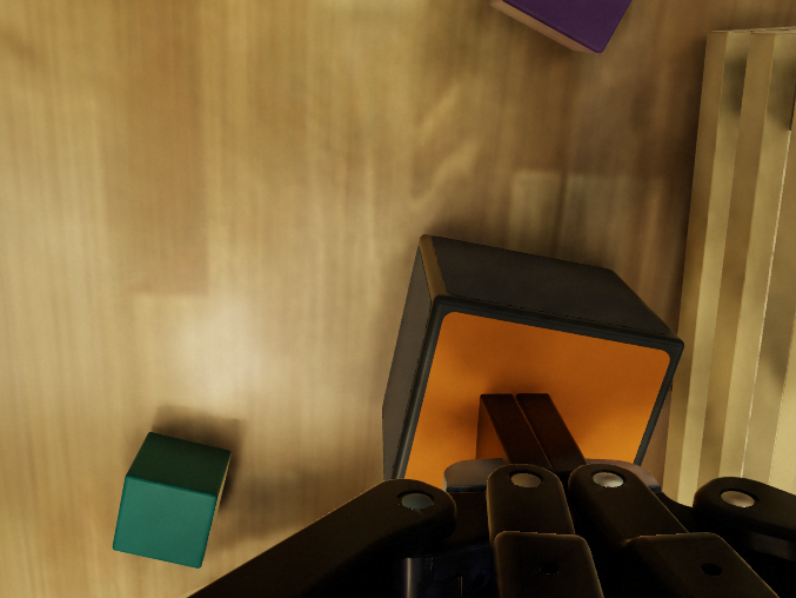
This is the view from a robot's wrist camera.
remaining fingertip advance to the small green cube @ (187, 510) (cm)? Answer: Looks like 3.1 centimetres.
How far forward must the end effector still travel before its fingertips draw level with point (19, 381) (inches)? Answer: Roughly 2.2 inches.
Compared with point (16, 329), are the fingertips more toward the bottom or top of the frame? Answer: The fingertips are nearer the bottom of the frame than point (16, 329).
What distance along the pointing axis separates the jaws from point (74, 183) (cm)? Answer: About 5.3 centimetres, forward only.
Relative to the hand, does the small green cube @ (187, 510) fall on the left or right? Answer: Should be left.
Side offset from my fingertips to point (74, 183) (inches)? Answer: It's 4.2 inches to the left.
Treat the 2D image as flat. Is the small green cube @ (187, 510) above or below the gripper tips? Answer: In the 2D image, the small green cube @ (187, 510) is below the gripper tips.
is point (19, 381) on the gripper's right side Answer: no
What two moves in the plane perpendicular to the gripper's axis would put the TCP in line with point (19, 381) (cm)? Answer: The gripper should go 13.2 centimetres to the left and 1.0 centimetres down.
